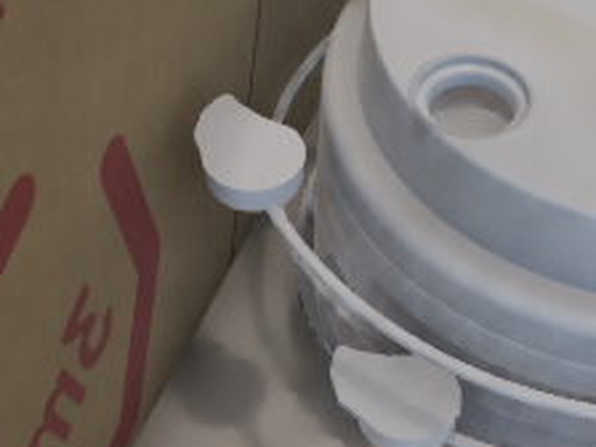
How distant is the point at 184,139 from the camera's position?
0.196m

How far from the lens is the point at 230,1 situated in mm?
198

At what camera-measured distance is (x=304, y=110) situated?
0.247m

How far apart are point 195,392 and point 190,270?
0.060ft

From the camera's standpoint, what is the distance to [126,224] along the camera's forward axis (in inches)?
7.26

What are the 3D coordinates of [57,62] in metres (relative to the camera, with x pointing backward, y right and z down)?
(-0.154, -0.025, -0.017)

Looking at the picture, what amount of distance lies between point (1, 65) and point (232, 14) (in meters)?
0.062

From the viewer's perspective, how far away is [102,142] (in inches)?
6.71

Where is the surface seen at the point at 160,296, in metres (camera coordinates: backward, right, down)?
(-0.204, -0.019, 0.010)

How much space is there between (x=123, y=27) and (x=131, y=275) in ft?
0.121

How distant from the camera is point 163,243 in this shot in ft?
0.653

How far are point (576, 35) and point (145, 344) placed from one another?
2.79 inches

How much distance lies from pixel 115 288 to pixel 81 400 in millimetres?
14

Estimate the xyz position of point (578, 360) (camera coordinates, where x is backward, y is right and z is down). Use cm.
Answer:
(-17.2, 3.3, 1.6)

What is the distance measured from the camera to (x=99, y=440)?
196 millimetres

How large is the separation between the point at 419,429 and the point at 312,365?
0.044m

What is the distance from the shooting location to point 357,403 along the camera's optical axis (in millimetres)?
180

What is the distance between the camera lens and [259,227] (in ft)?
0.780
